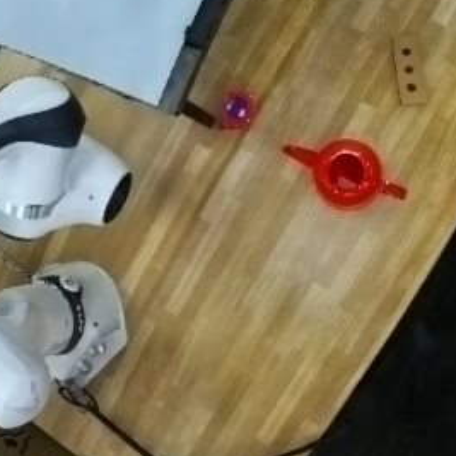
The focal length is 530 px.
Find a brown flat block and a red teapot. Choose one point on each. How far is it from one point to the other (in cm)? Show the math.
Brown flat block: pixel (409, 62), depth ~ 78.2 cm
Red teapot: pixel (354, 163), depth ~ 81.5 cm
Gap across the image ~ 18.2 cm
Depth gap = 81.5 - 78.2 = 3.3 cm
Total distance = sqrt(gap across the image**2 + depth gap**2) = sqrt(18.2**2 + 3.3**2) = 18.5 cm
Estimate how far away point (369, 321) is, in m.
0.83
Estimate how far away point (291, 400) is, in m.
0.86
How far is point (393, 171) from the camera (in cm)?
81.0
